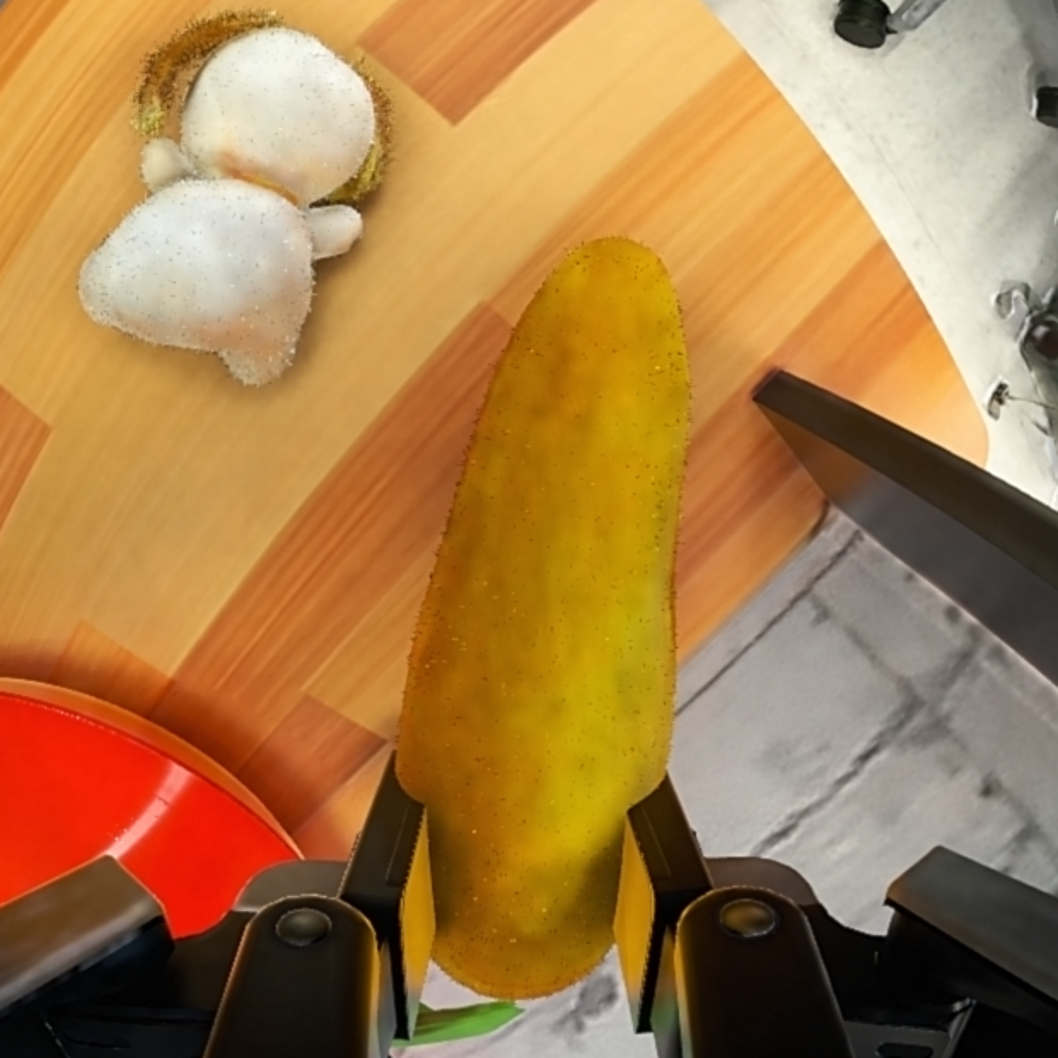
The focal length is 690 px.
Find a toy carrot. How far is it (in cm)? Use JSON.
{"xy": [553, 625], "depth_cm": 7.0}
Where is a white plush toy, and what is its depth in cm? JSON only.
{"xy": [241, 229], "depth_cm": 9.4}
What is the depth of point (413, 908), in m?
0.066
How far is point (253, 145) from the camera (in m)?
0.092
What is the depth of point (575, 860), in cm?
7.4
